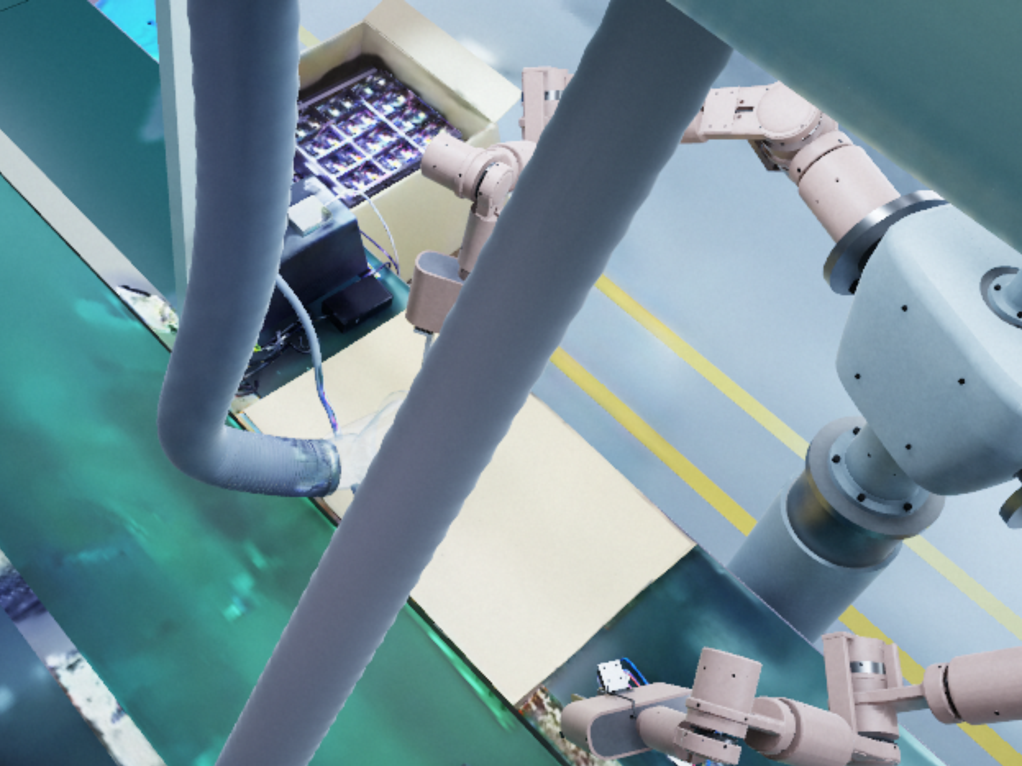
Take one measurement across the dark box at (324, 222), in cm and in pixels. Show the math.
Physical size: about 18.5 cm
Edge pixels: (309, 175), (344, 283)
Size in the image = sqrt((344 - 309)^2 + (283 - 175)^2) = 114 px
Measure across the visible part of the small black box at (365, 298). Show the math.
Physical size: about 10.8 cm
Edge pixels: (329, 319), (385, 287)
Size in the image = sqrt((385 - 329)^2 + (319 - 287)^2) = 64 px
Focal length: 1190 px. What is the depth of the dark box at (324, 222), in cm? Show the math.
Distance from the camera = focal length * physical size / size in the image = 1190 * 18.5 / 114 = 193.1 cm
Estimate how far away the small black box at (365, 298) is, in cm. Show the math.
Distance from the camera = focal length * physical size / size in the image = 1190 * 10.8 / 64 = 200.8 cm
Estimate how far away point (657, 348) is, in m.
2.86
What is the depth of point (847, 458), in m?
1.55
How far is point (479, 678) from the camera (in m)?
1.60
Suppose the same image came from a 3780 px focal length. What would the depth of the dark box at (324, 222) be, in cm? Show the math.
Distance from the camera = focal length * physical size / size in the image = 3780 * 18.5 / 114 = 613.4 cm
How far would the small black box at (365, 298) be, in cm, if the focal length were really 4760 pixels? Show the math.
Distance from the camera = focal length * physical size / size in the image = 4760 * 10.8 / 64 = 803.2 cm
